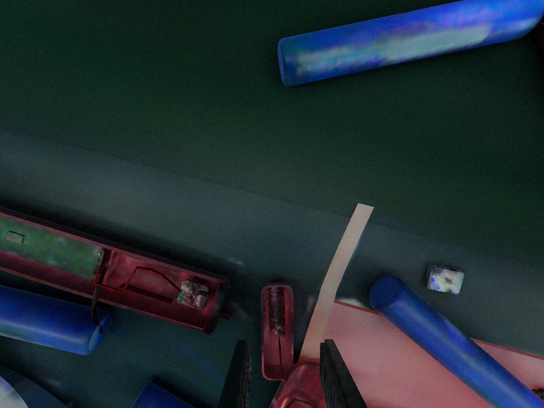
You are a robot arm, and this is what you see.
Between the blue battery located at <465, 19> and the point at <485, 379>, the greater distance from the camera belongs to the point at <485, 379>.
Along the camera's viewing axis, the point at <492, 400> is 0.151 m out.
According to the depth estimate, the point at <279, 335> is 0.166 m from the camera.
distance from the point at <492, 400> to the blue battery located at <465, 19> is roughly 0.220 m
